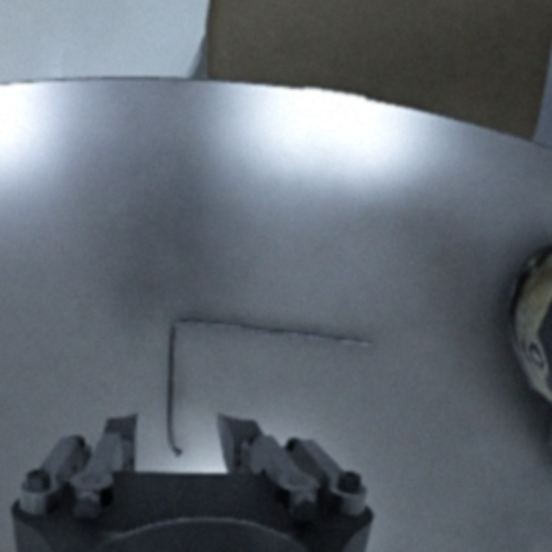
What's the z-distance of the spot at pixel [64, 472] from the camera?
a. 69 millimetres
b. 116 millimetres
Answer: b. 116 millimetres
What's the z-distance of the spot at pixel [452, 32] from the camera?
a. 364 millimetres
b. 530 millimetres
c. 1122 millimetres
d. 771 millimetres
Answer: b. 530 millimetres
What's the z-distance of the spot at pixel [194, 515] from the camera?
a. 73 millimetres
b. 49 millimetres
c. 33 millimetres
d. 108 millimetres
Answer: d. 108 millimetres
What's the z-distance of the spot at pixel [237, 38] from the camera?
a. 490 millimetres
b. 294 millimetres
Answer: a. 490 millimetres
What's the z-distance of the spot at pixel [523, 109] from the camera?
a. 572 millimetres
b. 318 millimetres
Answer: a. 572 millimetres
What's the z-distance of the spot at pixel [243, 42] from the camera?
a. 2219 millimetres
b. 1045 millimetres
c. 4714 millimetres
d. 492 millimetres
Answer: d. 492 millimetres
